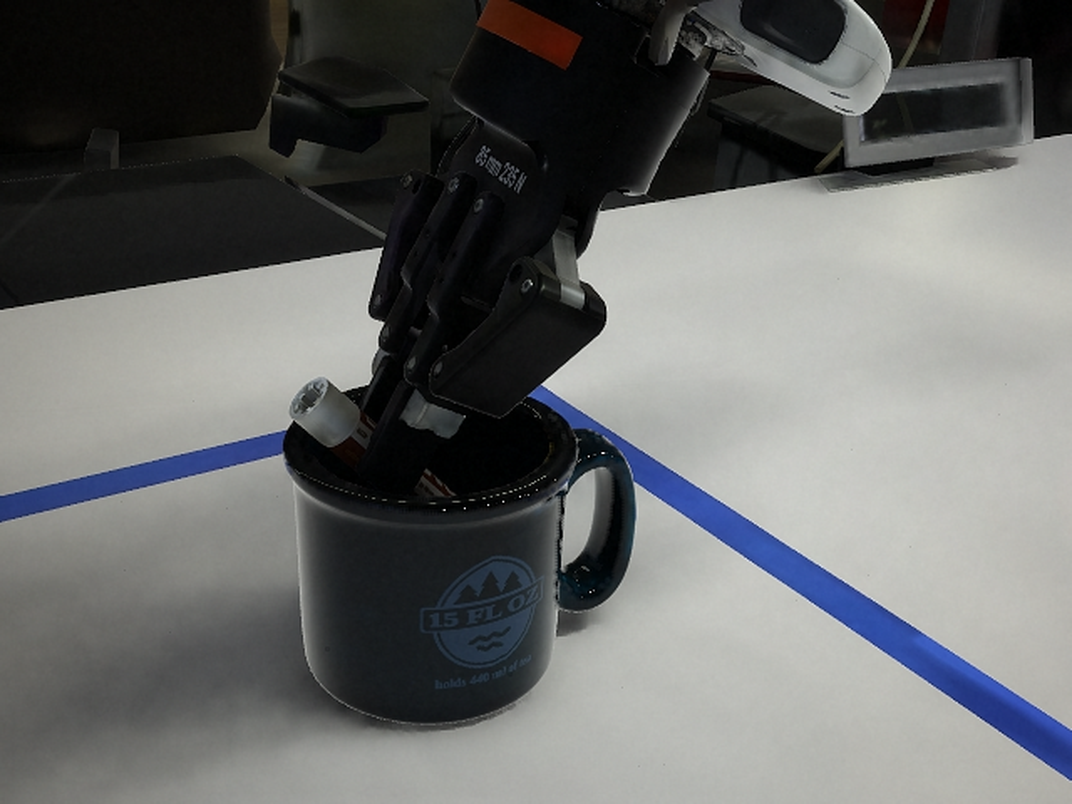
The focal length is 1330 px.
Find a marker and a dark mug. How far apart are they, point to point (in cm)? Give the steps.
Marker: at (320, 407), depth ≈ 44.3 cm
Dark mug: at (486, 597), depth ≈ 44.9 cm
Difference across the image ≈ 8.4 cm
Depth difference = 44.9 - 44.3 = 0.6 cm
Distance = √(difference across the image² + depth difference²) = √(8.4² + 0.6²) = 8.4 cm
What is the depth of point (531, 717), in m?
0.477
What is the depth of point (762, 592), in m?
0.558
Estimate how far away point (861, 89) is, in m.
0.395
